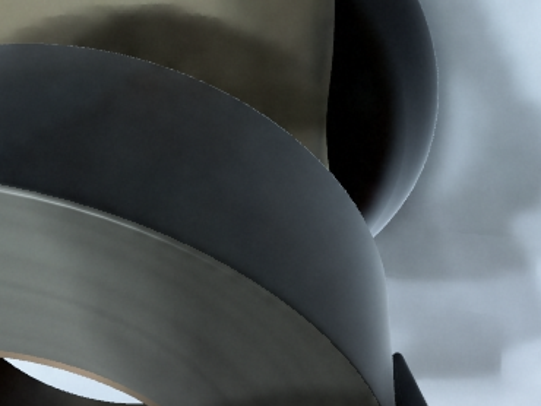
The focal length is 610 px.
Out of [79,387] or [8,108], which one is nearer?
[8,108]

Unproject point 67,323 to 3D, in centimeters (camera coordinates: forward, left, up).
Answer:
(10.0, 3.1, -1.8)

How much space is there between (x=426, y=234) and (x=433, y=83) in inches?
3.20

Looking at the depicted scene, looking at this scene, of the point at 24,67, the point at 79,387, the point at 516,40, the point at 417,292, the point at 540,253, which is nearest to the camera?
the point at 24,67

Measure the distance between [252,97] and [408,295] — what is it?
0.167 meters

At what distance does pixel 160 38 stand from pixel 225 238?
9.4cm

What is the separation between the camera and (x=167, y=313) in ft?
0.315

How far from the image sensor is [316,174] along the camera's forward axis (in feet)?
0.417

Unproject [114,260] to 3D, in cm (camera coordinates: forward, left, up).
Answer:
(9.1, 2.2, -0.8)

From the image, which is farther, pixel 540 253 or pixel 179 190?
pixel 540 253

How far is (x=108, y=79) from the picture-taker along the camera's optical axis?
4.51 inches

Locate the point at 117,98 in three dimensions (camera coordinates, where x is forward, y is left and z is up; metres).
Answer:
(0.110, 0.026, 0.018)

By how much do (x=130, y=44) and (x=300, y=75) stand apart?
1.85 inches

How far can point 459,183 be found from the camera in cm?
26.2

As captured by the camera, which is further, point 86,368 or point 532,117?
point 532,117

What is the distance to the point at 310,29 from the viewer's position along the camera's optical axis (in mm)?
166

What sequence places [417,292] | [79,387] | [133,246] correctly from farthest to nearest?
[79,387], [417,292], [133,246]

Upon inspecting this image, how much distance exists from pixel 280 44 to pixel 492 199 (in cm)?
14.5

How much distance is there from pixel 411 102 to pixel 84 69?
133 mm

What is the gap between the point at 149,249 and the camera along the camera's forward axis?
0.292 ft

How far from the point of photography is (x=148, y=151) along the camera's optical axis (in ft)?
0.330

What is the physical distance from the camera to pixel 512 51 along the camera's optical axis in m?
0.224

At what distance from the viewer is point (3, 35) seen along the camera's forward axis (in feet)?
0.568
